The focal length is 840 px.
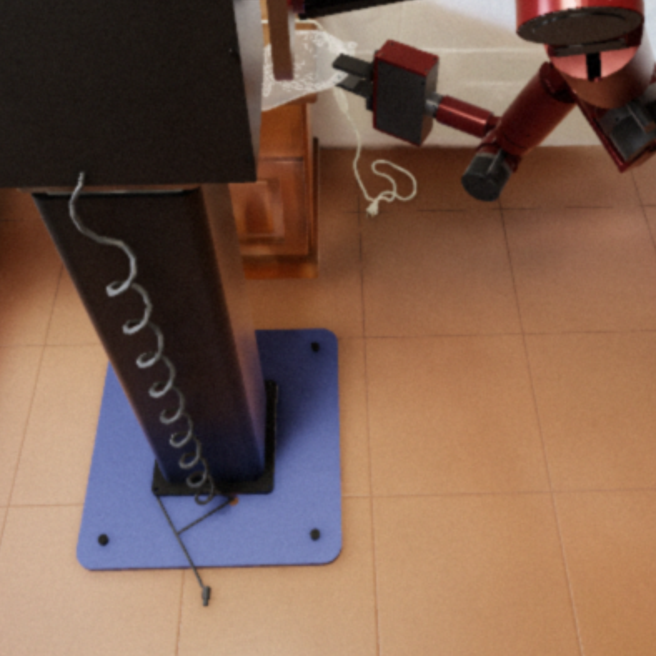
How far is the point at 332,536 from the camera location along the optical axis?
1.394 meters

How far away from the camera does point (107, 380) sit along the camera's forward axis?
1541 millimetres

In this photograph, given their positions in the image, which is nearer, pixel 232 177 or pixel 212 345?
pixel 232 177

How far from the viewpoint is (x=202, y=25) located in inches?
23.52

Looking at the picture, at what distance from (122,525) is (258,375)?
0.328 meters

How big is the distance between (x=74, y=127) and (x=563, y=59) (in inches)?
16.82

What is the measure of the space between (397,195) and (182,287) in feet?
2.984

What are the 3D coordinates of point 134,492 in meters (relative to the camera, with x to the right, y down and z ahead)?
(-0.319, 0.266, 1.438)

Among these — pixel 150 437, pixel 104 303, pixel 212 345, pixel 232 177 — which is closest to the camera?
pixel 232 177

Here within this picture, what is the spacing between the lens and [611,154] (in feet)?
3.049

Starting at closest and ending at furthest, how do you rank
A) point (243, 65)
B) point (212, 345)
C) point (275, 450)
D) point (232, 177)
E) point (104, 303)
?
1. point (243, 65)
2. point (232, 177)
3. point (104, 303)
4. point (212, 345)
5. point (275, 450)

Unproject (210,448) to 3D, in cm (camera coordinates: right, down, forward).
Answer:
(-17.7, 17.9, 130.8)

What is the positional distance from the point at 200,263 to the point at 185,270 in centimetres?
2.1

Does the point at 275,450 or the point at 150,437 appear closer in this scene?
the point at 150,437

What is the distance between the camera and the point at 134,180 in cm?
75.0

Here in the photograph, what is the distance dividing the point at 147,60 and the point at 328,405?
0.954 m

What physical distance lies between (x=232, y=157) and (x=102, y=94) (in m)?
0.124

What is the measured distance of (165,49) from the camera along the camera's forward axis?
61.7cm

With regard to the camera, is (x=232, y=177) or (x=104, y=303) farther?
(x=104, y=303)

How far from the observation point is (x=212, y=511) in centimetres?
141.3

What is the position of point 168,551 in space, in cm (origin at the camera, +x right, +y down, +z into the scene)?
(-25.0, 34.8, 138.9)

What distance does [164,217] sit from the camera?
0.813 meters

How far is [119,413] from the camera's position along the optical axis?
1.509 m
